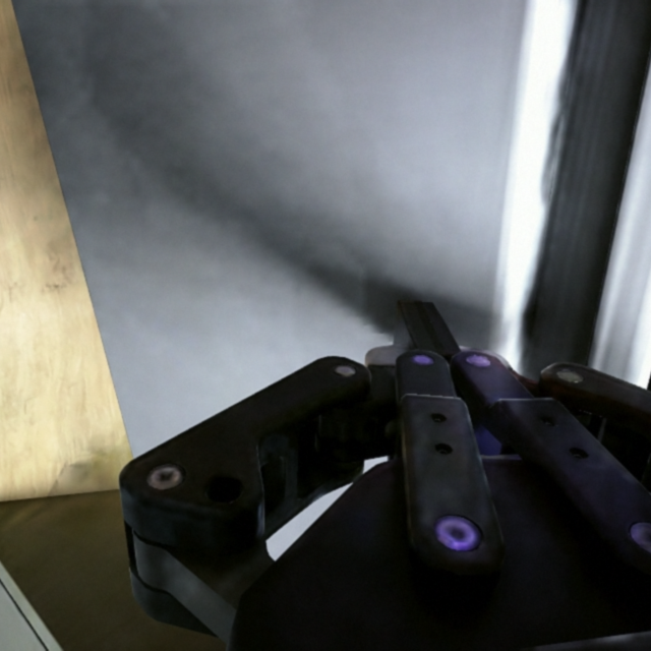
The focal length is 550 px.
### Along the approach axis only, how far from the fingertips to the surface at (262,136)?
44 mm

### How far do I need to slide sideways to line up with the surface at (192,9)?
Left by 72 mm

### State the lateral offset of the surface at (208,273) with respect to the gripper tips.
Left by 76 mm

### Report the surface at (262,136)'s offset above or below the gripper's aim line in the gripper's frame.
Up by 53 mm

### In the left-right direction, how far is the surface at (262,136) from the fingers?
Left by 48 mm

### camera view, up or down, to get the fingers pointed at the surface at (192,9)
Up

